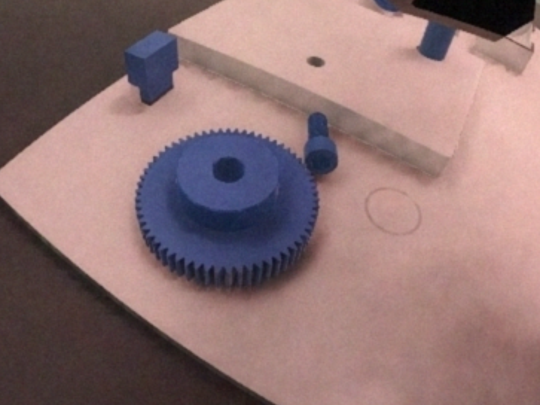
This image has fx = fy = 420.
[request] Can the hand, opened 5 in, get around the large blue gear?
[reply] Yes
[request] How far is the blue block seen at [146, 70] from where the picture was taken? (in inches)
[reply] 6.1 in or so.
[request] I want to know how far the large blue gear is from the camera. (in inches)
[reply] Looks like 4.8 in.
